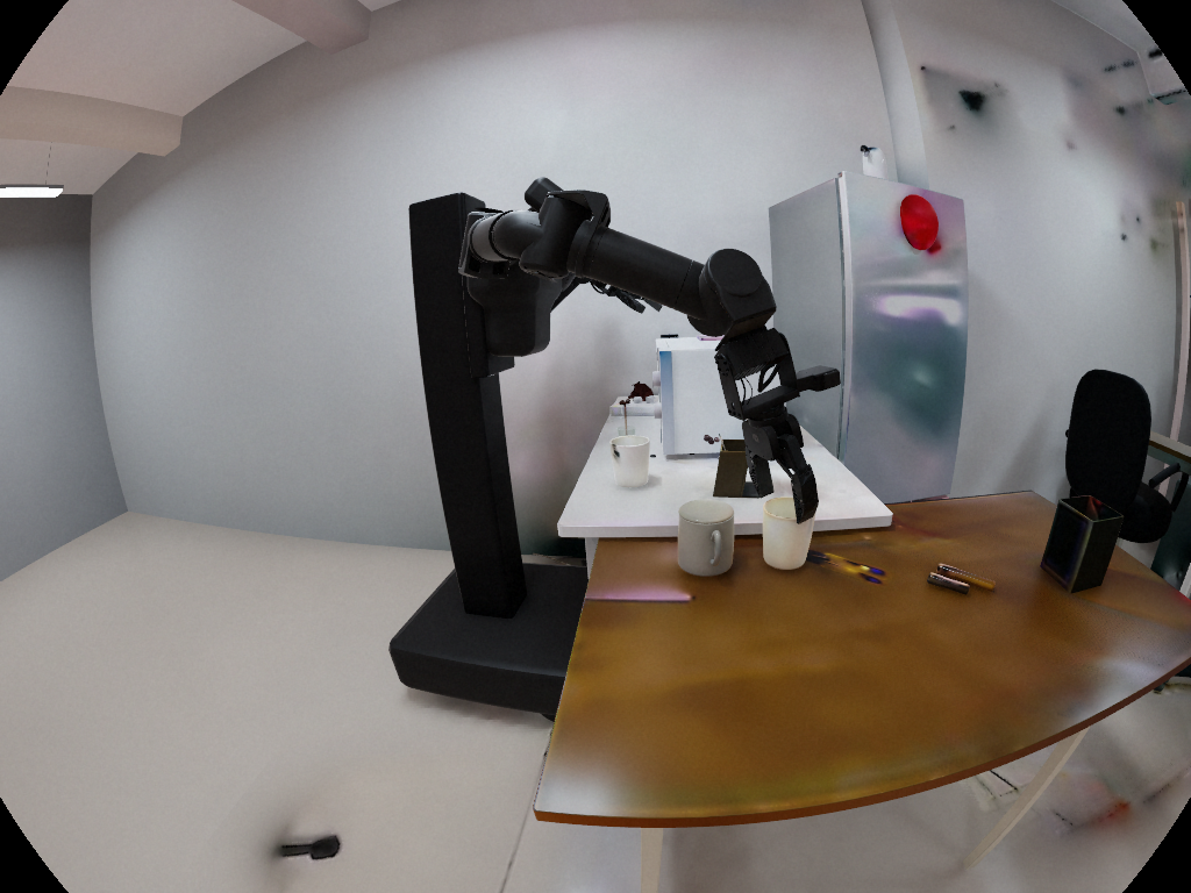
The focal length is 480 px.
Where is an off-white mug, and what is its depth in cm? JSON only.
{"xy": [714, 548], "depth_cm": 65.4}
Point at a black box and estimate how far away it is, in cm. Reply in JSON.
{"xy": [1072, 569], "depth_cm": 43.7}
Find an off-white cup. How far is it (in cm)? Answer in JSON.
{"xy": [779, 522], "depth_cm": 63.8}
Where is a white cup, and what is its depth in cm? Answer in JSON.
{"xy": [627, 471], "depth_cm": 94.3}
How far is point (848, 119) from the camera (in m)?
1.483
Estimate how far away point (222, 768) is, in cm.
86.9
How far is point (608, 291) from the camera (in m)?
1.535
